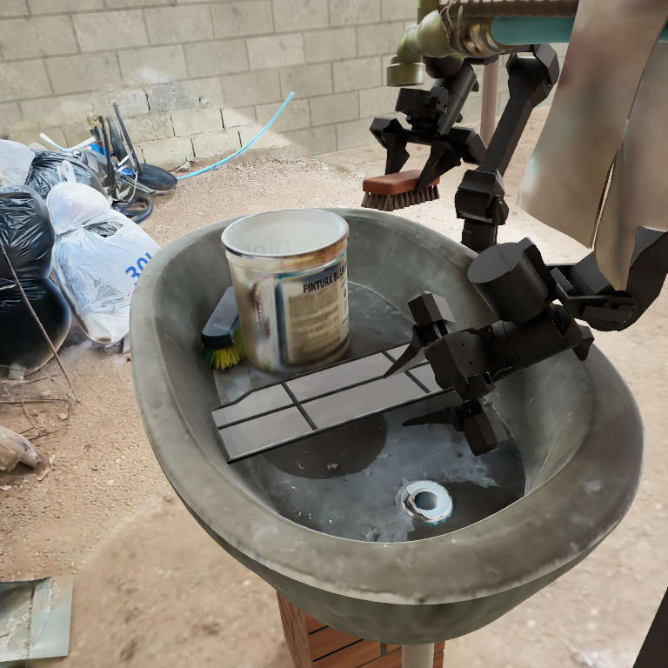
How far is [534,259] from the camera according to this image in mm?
531

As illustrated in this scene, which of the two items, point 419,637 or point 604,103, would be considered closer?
point 604,103

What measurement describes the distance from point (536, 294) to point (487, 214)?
0.551 metres

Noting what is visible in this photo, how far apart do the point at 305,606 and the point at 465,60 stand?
0.799 m

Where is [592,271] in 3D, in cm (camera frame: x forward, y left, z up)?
(55.3, -25.3, 6.1)

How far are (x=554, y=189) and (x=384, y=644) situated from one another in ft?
3.109

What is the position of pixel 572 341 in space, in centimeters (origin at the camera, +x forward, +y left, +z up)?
(56.2, -23.7, -0.7)

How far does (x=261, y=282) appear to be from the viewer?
74.8 cm

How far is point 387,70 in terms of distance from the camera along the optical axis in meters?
0.371

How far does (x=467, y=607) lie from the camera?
1.352 ft

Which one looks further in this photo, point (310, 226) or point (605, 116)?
point (310, 226)

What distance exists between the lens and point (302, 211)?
859mm

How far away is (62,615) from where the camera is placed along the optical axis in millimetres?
1418

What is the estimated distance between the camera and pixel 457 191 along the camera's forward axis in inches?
41.69

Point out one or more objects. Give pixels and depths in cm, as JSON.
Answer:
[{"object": "brown wooden scrub brush", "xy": [390, 190], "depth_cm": 80.8}, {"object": "white plastic bucket", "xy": [296, 323], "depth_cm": 77.7}]

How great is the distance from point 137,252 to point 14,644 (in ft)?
4.819

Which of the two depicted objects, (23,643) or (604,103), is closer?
(604,103)

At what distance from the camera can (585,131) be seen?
23.9 centimetres
